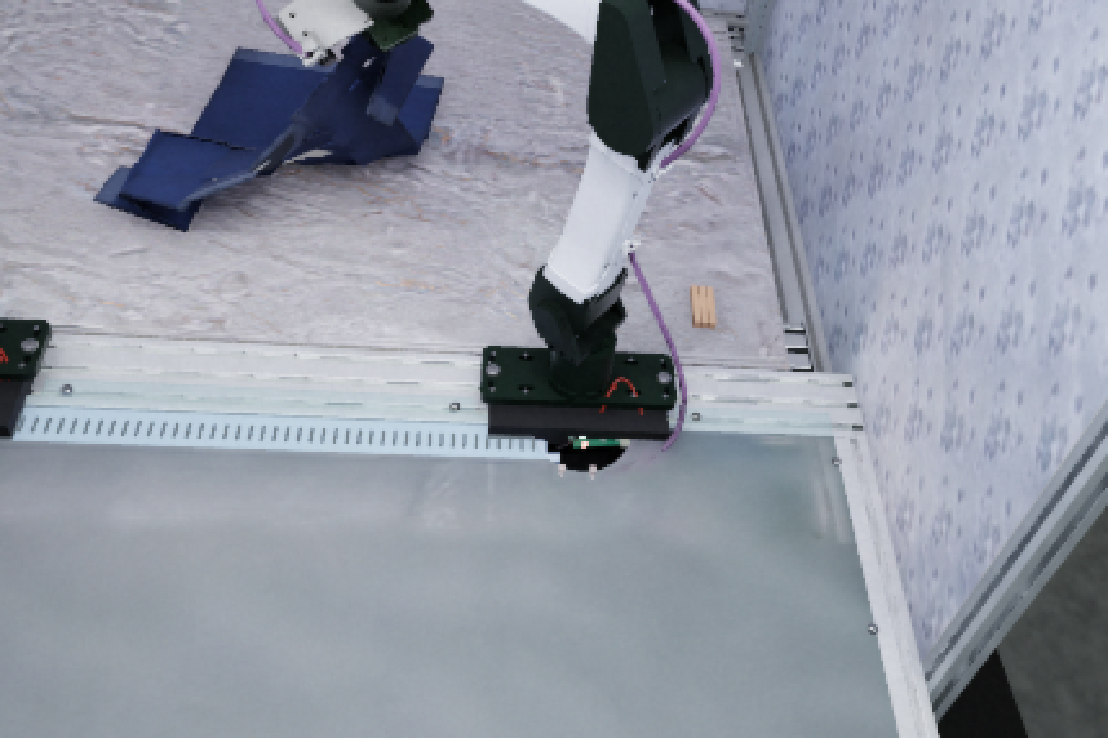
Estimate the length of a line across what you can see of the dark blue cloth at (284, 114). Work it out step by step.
Actual size ~ 38.0 cm
Edge pixels: (113, 172), (423, 68)
Size in pixels = sqrt((423 - 113)**2 + (172 - 68)**2) = 327 px
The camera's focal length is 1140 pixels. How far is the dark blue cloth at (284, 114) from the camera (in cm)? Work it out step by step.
Distance = focal length * actual size / size in pixels = 1140 * 38.0 / 327 = 132.5 cm
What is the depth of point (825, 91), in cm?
144.8
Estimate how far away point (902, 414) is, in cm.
113.1
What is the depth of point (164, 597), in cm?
96.2
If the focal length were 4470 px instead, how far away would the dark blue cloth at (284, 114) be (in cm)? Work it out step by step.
Distance = focal length * actual size / size in pixels = 4470 * 38.0 / 327 = 519.4 cm
